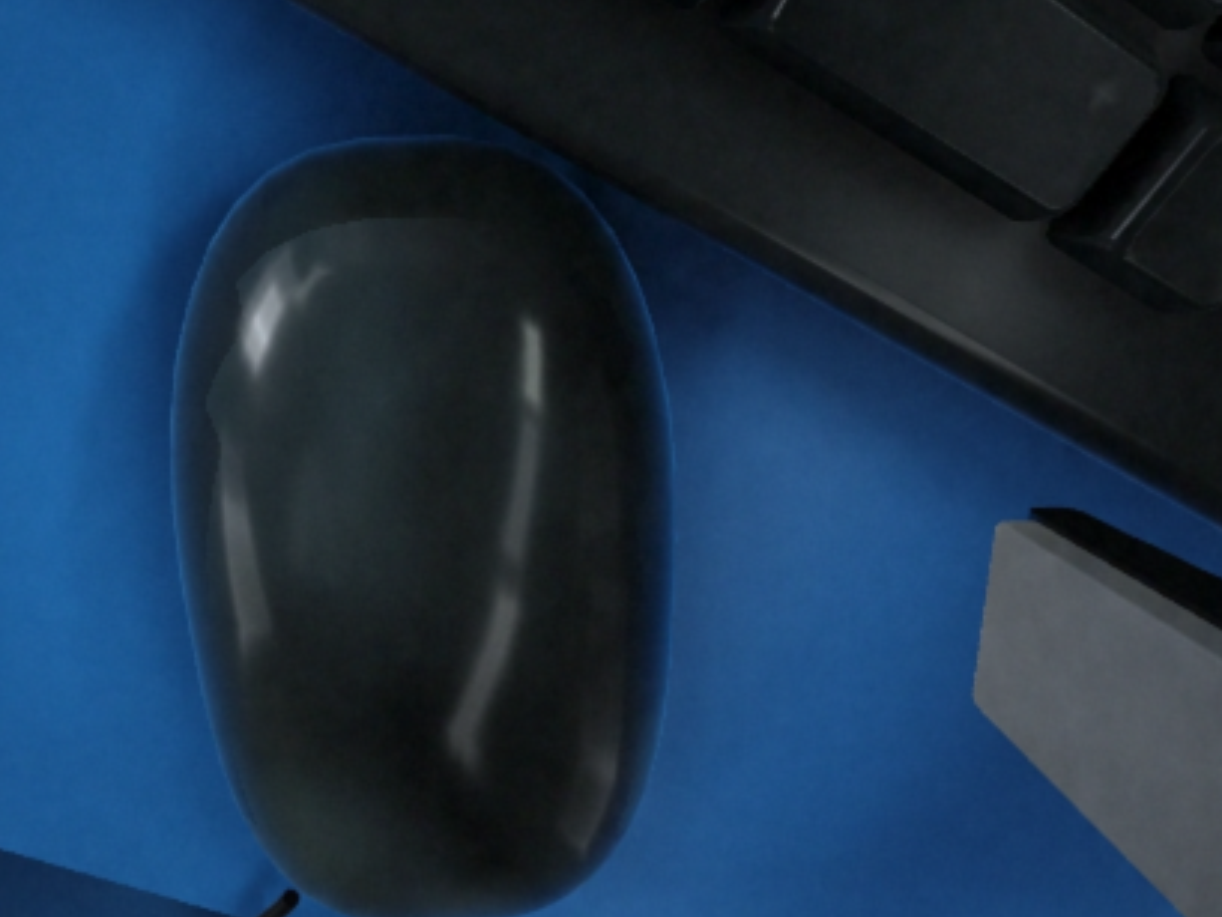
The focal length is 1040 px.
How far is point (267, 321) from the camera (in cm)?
9.4
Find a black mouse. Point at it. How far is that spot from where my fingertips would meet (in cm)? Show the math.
Where the fingertips would meet: at (472, 621), depth ≈ 9.0 cm
Black mouse: at (404, 350), depth ≈ 9.2 cm
Forward = object depth − fingertip depth = 9.2 − 9.0 = 0.2 cm
Right of the fingertips ≈ -0.6 cm
Down from the fingertips ≈ -2.4 cm
Straight-line distance = √(forward² + right² + down²) = √(0.2² + (-0.6)² + (-2.4)²) = 2.5 cm
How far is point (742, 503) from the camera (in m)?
0.137
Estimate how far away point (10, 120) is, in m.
0.107
